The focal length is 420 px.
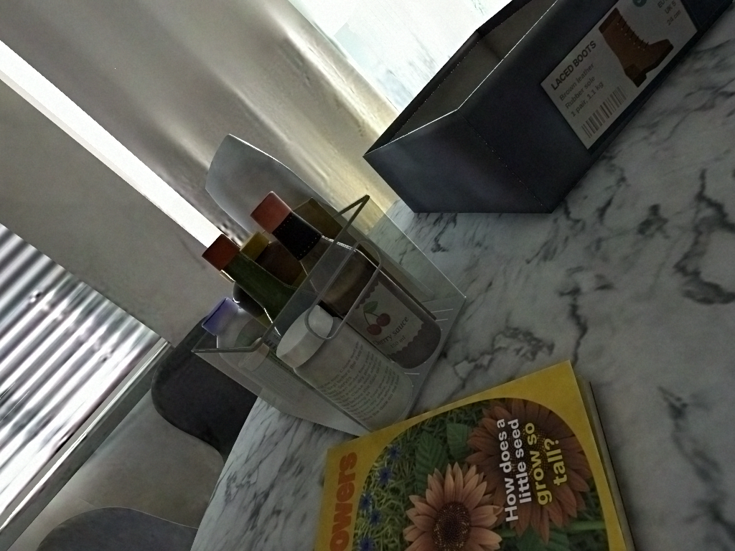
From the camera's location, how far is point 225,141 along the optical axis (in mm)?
368

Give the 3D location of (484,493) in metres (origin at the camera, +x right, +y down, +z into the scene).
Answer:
(0.057, 0.106, 0.203)

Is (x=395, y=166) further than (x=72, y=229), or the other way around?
(x=72, y=229)

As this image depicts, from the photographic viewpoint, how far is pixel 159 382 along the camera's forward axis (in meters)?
1.325

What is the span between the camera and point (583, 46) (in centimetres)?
33.5

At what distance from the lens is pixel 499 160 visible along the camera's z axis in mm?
337

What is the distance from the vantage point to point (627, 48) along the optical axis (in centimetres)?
34.7

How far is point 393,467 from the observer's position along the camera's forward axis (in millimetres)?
256

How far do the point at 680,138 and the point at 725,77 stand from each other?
6.2cm

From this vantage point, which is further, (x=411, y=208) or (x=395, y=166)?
(x=411, y=208)

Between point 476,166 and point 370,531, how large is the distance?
0.976 ft

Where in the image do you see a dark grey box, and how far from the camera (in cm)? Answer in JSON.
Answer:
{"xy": [499, 125], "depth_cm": 32.6}

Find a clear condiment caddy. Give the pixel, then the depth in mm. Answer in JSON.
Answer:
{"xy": [347, 388], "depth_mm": 287}

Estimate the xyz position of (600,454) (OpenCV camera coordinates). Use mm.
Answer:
(101, 78, 181)

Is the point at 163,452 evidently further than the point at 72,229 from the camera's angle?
Yes

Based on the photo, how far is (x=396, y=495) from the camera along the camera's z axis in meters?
0.242

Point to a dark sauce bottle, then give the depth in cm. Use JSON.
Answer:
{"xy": [255, 281], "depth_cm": 32.8}

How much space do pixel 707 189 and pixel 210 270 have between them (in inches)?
56.44

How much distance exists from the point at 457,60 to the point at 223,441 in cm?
126.3

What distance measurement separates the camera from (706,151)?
10.63 inches
